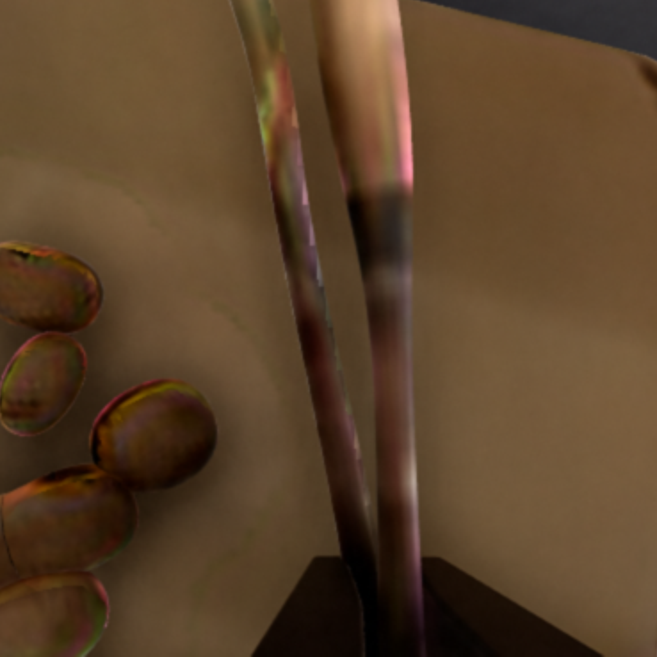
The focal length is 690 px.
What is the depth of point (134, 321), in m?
0.11
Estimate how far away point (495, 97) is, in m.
0.13
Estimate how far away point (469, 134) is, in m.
0.13
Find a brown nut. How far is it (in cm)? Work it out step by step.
Pixel: (168, 451)
Edge pixels: (96, 465), (211, 408)
Apparent span = √((211 − 96)² + (465 − 408)²) = 128 px
True span ≈ 1.7 cm
Distance from the camera = focal length × true span / apparent span = 690 × 1.7 / 128 = 9.2 cm
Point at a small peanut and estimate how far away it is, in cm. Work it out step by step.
Pixel: (20, 405)
Edge pixels: (11, 432), (69, 336)
Apparent span = √((69 − 11)² + (432 − 336)²) = 112 px
True span ≈ 1.6 cm
Distance from the camera = focal length × true span / apparent span = 690 × 1.6 / 112 = 9.9 cm
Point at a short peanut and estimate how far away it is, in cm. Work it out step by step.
Pixel: (68, 289)
Edge pixels: (24, 329), (48, 247)
Apparent span = √((48 − 24)² + (329 − 247)²) = 85 px
True span ≈ 1.3 cm
Distance from the camera = focal length × true span / apparent span = 690 × 1.3 / 85 = 10.6 cm
